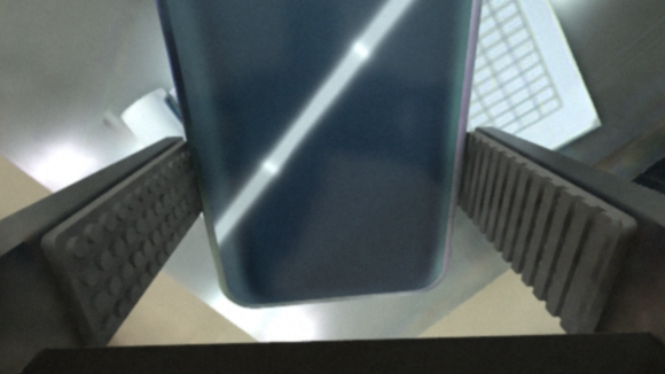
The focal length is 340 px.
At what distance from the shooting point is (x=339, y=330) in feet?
1.179

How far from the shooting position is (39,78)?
0.299 m

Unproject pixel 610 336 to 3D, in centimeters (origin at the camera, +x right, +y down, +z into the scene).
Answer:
(2.2, 1.2, 2.7)

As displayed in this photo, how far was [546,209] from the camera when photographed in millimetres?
62

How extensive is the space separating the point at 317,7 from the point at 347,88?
0.019m

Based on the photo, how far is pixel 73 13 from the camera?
279 mm

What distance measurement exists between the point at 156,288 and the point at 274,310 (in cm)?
131.8

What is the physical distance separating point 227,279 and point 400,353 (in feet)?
0.293

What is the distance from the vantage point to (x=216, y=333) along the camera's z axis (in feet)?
4.860

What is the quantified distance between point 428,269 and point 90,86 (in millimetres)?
328

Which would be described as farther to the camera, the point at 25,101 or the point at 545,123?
the point at 25,101

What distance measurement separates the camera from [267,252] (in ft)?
0.335

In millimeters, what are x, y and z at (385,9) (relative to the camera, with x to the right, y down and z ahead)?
(12, -40, 80)

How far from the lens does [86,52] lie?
0.945 ft

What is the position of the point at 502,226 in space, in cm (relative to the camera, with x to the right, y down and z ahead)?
(3.8, 0.9, 7.7)

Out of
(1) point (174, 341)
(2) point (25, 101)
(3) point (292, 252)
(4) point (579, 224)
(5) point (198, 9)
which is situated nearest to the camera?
(4) point (579, 224)

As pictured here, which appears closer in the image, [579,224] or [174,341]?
[579,224]

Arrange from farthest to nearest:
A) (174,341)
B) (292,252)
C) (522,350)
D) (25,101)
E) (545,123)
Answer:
(174,341) → (25,101) → (545,123) → (292,252) → (522,350)

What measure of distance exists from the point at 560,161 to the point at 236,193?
0.076 meters

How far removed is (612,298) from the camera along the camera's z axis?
5.1 centimetres

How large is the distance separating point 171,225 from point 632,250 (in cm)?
8.5

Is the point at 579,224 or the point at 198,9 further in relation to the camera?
the point at 198,9

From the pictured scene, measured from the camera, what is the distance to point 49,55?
291 millimetres
